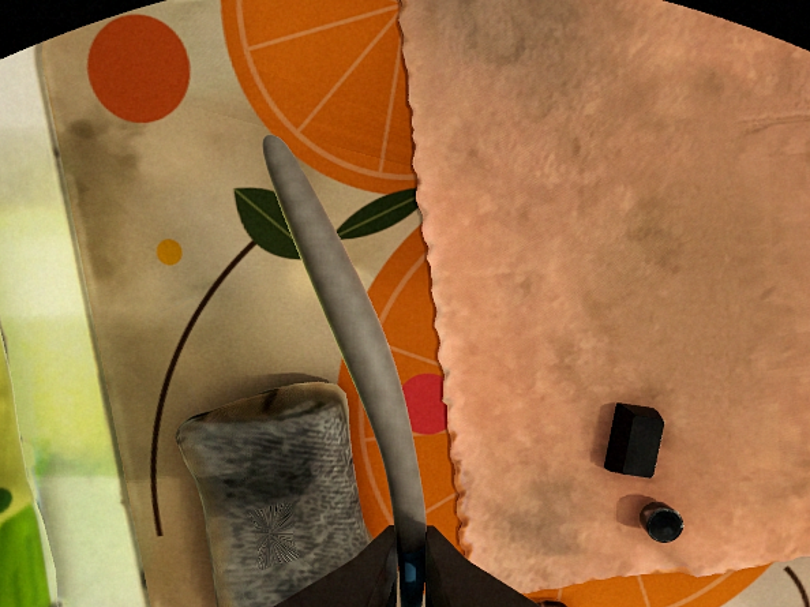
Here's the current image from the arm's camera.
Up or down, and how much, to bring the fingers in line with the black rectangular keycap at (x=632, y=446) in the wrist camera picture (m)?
up: 0.010
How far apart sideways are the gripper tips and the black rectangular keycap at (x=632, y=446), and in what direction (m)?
right: 0.097
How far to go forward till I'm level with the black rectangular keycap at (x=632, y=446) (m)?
0.052
